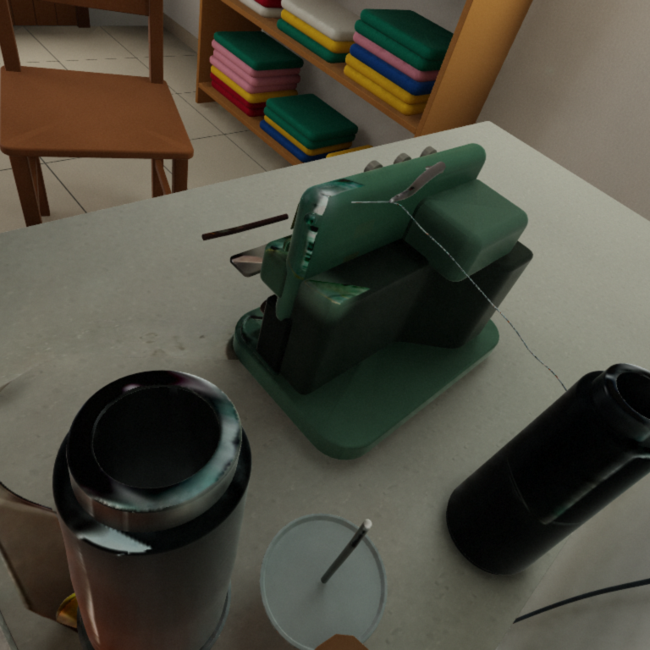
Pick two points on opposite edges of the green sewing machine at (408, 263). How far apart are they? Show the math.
Real size ≈ 26.1 cm
Endpoints: (258, 383), (498, 193)
Size in pixels = √((498 − 258)² + (383 − 193)²) = 306 px
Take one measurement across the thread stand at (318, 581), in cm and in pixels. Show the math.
Real size ≈ 8.0 cm
Endpoints: (260, 581), (386, 581)
Size in pixels = 386 − 260 = 126 px
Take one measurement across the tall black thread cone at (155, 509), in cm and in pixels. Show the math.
Real size ≈ 5.4 cm
Endpoints: (56, 509), (244, 509)
Size in pixels = 244 − 56 = 188 px
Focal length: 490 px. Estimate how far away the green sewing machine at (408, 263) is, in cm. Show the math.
Depth = focal length × real size ÷ size in pixels = 490 × 26.1 ÷ 306 = 41.8 cm
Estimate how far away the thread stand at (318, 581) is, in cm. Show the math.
Depth = focal length × real size ÷ size in pixels = 490 × 8.0 ÷ 126 = 31.1 cm
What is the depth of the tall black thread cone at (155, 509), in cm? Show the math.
Depth = focal length × real size ÷ size in pixels = 490 × 5.4 ÷ 188 = 14.1 cm
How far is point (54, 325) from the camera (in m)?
0.42
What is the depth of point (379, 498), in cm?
39.0
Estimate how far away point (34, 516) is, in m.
0.32
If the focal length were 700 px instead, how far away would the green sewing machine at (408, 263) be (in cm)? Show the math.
Depth = focal length × real size ÷ size in pixels = 700 × 26.1 ÷ 306 = 59.7 cm
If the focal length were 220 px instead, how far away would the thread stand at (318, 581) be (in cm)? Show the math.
Depth = focal length × real size ÷ size in pixels = 220 × 8.0 ÷ 126 = 14.0 cm
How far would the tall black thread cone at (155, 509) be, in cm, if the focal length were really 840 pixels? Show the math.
Depth = focal length × real size ÷ size in pixels = 840 × 5.4 ÷ 188 = 24.1 cm
